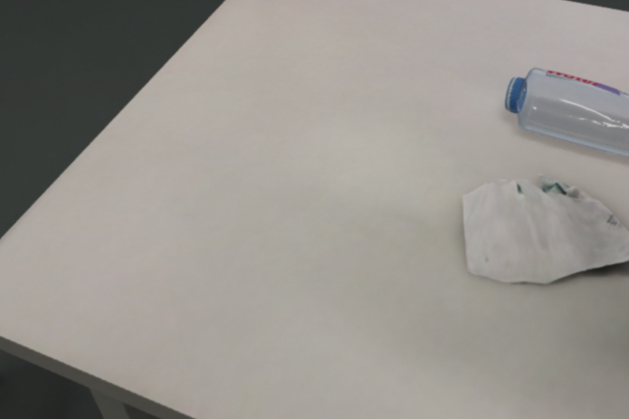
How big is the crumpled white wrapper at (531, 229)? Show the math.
Physical size ~ 12.5 cm
Edges: (465, 240), (615, 217)
Apparent size = sqrt((615 - 465)**2 + (240 - 217)**2) = 152 px
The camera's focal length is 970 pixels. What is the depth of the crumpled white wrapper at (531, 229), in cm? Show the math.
Distance from the camera = focal length * physical size / apparent size = 970 * 12.5 / 152 = 79.8 cm
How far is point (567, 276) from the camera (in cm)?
77.8
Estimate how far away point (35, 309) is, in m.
0.813
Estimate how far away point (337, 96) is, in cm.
98.0
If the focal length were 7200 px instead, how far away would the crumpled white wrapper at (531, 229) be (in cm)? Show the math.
Distance from the camera = focal length * physical size / apparent size = 7200 * 12.5 / 152 = 592.1 cm
